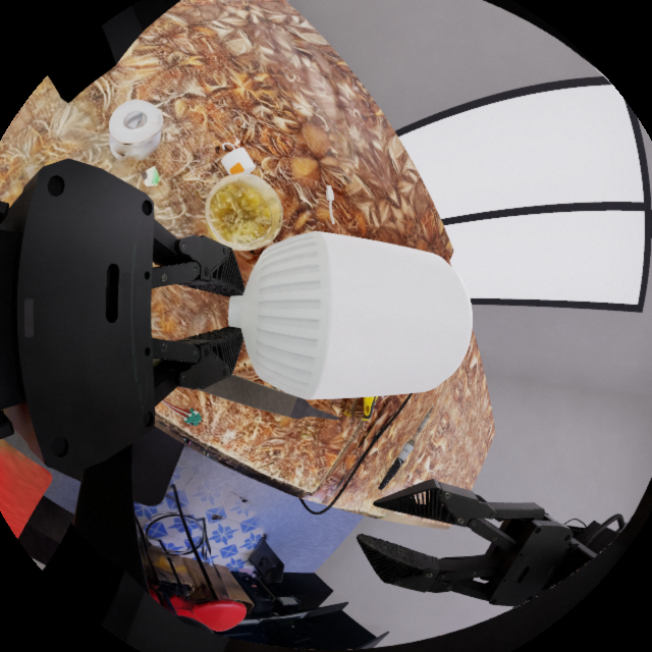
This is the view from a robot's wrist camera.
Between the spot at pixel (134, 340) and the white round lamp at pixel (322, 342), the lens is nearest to the spot at pixel (134, 340).
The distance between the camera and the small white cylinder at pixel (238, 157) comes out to nineteen centimetres.
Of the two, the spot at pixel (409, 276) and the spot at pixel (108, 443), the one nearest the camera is the spot at pixel (108, 443).
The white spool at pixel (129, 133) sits twelve centimetres from the camera.
